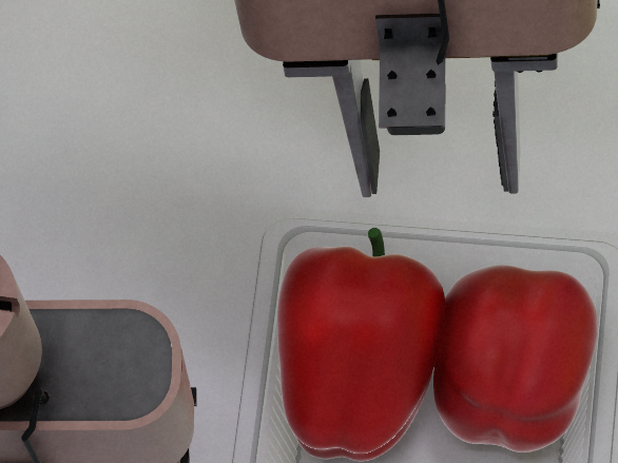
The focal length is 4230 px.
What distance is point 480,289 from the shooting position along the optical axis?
189.6cm

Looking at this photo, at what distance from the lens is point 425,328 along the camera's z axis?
189.1 centimetres

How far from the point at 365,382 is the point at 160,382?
0.237 m

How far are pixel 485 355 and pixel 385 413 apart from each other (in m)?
0.053

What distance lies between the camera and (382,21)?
1718 millimetres

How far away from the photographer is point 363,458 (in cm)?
192.2

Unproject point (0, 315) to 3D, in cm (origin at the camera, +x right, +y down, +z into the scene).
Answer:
(-11.4, 3.1, 156.9)

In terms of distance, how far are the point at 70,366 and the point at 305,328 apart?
0.786ft

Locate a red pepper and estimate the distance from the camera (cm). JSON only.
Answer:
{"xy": [393, 314], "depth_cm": 188.5}

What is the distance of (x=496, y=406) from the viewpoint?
1886 millimetres

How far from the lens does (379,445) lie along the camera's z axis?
6.247ft

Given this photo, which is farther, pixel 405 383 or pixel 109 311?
pixel 405 383

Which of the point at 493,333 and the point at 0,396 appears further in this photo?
the point at 493,333

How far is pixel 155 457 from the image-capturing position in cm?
172.1

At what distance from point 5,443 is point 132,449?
5.1cm

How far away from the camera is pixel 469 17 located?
1.718 metres

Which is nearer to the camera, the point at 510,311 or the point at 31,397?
the point at 31,397

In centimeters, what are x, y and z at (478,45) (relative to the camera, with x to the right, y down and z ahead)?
(6.9, -7.6, 173.1)
